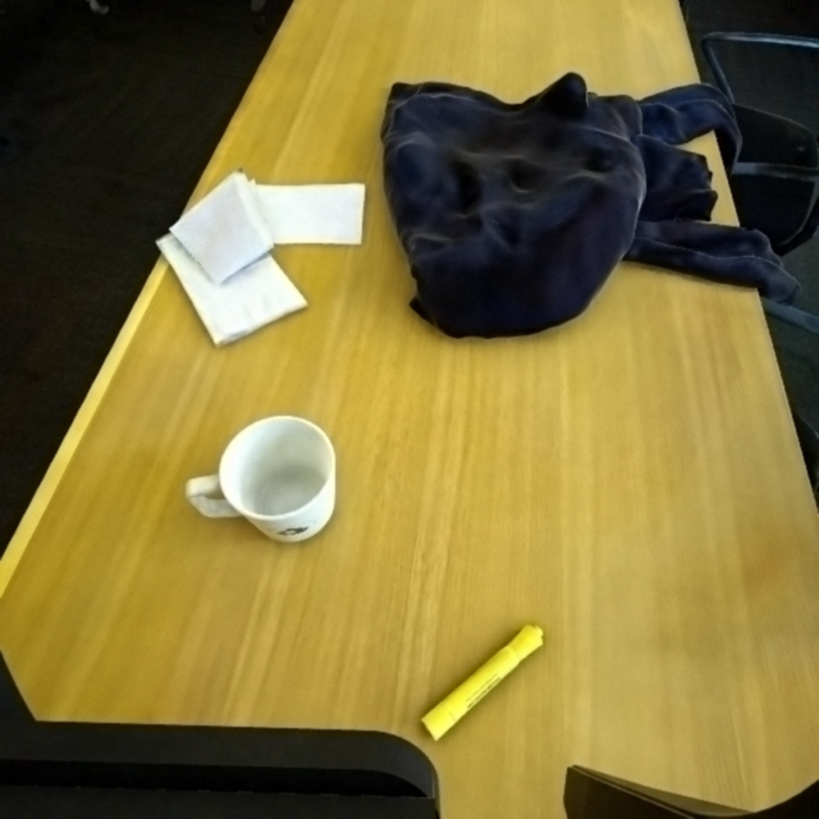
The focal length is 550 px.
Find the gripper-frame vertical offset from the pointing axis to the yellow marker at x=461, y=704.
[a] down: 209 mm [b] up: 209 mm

[a] down: 209 mm

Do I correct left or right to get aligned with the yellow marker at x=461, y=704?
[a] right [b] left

[a] right

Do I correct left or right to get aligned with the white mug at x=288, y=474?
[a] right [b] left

[b] left

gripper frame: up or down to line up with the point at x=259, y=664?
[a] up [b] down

[b] down

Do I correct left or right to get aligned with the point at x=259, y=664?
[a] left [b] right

[a] left

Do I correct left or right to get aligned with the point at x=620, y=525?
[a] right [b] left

[a] right

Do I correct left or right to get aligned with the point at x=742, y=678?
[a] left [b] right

[b] right

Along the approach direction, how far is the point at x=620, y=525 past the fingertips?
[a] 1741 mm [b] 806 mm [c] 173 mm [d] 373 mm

[d] 373 mm

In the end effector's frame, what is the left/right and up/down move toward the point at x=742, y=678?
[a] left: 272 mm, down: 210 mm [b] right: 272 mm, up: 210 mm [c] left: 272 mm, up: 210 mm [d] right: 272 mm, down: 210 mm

[d] right: 272 mm, down: 210 mm

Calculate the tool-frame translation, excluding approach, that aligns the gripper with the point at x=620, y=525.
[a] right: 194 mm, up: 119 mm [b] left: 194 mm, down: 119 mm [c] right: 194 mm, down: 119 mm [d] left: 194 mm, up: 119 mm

[c] right: 194 mm, down: 119 mm

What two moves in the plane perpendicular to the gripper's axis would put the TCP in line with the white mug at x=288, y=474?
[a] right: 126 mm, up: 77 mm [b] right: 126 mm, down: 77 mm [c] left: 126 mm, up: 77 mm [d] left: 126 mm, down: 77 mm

[d] left: 126 mm, down: 77 mm

